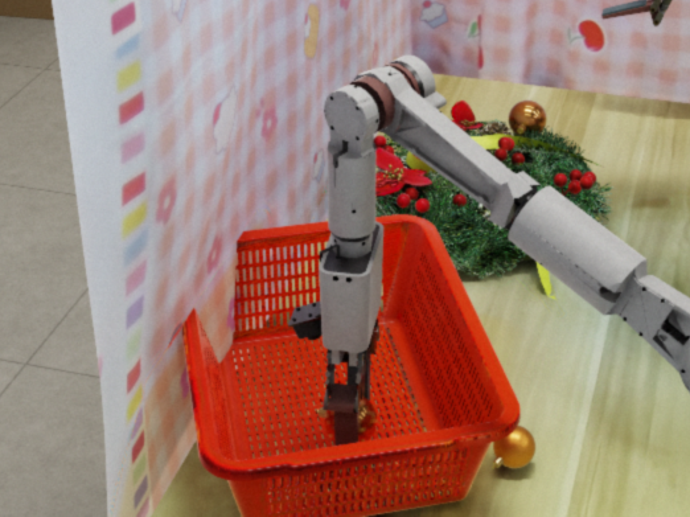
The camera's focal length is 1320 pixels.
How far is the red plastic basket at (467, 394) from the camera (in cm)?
118.6
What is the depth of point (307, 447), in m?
1.242
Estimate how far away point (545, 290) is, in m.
1.465
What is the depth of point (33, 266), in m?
2.825
